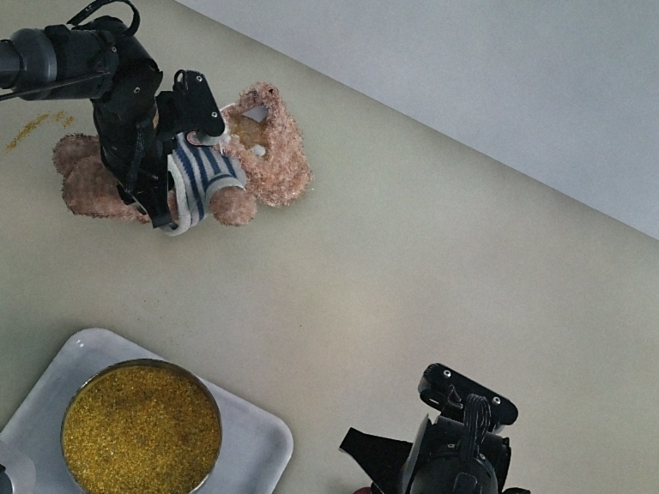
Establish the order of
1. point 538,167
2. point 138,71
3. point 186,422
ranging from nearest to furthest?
point 138,71
point 186,422
point 538,167

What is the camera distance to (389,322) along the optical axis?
1.097 m

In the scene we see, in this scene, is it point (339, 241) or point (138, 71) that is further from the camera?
point (339, 241)

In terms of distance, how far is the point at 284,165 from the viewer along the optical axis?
3.655 ft

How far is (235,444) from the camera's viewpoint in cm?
98.9

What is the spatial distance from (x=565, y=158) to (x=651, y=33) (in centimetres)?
22.5

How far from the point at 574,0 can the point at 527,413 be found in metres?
0.445

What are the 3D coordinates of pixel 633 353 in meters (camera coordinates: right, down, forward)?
(0.353, 0.124, 1.129)

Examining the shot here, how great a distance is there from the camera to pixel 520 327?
44.21 inches

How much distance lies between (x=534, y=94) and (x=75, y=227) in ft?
1.805

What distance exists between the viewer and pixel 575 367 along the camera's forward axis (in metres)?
1.106

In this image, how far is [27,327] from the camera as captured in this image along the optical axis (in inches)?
40.30

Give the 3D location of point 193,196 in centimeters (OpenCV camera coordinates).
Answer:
(-14.7, -5.4, 105.3)

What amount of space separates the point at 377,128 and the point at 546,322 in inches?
12.86

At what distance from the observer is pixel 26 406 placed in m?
0.963

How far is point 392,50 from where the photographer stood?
3.901ft

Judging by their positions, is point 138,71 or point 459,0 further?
point 459,0
